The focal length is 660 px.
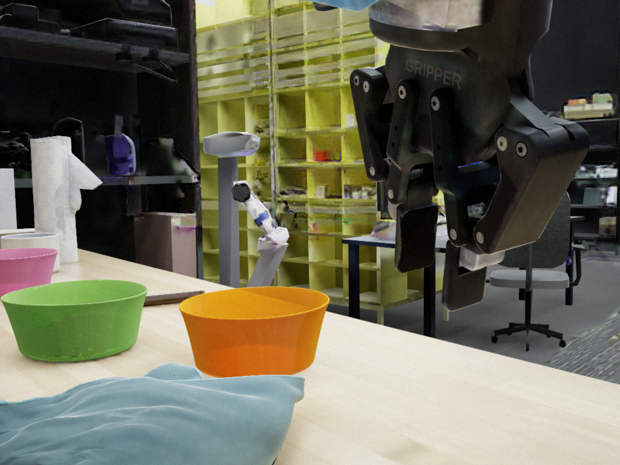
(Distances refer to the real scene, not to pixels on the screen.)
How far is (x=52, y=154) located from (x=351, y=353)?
28.72 inches

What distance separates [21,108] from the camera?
2013 mm

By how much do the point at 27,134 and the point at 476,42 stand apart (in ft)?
5.78

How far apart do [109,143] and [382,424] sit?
1.75 meters

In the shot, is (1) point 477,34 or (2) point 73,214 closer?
(1) point 477,34

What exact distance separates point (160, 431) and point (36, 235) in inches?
34.24

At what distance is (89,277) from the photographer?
953 millimetres

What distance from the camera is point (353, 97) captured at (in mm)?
345

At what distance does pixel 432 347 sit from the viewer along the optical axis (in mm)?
558

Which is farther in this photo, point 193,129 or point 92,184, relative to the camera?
point 193,129

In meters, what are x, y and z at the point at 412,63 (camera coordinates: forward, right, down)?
(0.296, 0.046, -0.076)

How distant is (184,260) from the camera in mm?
2146

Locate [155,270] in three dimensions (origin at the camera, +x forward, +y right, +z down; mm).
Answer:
(1001, -236, 59)

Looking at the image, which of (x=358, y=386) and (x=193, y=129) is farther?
(x=193, y=129)

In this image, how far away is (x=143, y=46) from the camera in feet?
6.60

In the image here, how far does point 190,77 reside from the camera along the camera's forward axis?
2.13m

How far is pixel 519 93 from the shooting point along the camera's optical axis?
260 millimetres
